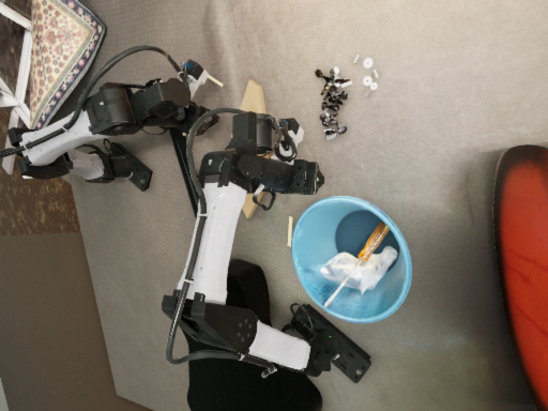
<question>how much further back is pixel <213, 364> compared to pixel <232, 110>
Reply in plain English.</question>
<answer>Pixel <213, 364> is farther by 297 millimeters.</answer>
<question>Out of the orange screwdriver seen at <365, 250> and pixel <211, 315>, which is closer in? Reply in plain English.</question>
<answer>It looks like pixel <211, 315> is nearer.</answer>
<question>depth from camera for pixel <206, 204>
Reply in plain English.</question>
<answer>It's about 587 millimeters away.</answer>
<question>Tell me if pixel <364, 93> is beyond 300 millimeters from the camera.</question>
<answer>yep</answer>
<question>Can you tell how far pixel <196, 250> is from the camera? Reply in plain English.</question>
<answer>561 millimeters from the camera.</answer>
